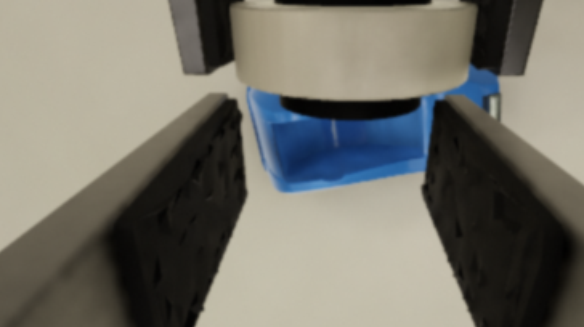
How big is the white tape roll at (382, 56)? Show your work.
Physical size ~ 3.6 cm
Edges: (234, 50), (471, 50)
Size in the image = 471 - 234 = 237 px
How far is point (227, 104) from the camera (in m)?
0.081
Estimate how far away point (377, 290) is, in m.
0.248
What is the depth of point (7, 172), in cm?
21.4
